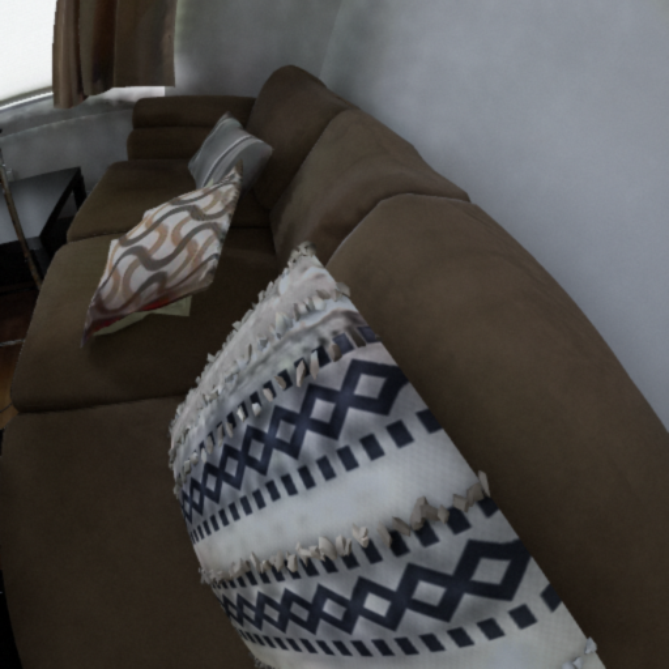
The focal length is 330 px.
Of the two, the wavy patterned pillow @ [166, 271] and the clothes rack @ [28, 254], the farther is the clothes rack.
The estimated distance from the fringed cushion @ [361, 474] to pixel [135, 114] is 165 centimetres.
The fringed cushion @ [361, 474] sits 22 centimetres from the camera.
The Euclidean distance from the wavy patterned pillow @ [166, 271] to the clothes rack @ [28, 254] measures 79 centimetres.
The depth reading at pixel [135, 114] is 104 centimetres.
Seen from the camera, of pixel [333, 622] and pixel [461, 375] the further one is pixel [461, 375].
